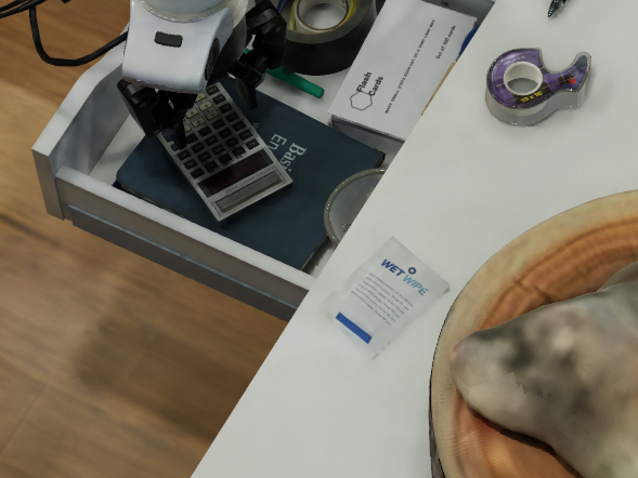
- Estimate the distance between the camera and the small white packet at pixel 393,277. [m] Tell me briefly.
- Estimated at 2.55 m.
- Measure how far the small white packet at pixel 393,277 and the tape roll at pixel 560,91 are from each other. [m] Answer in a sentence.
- My estimate is 0.19 m.
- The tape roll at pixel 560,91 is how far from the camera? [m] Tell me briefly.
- About 2.59 m.
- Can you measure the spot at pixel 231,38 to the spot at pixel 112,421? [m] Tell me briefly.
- 0.74 m or so.
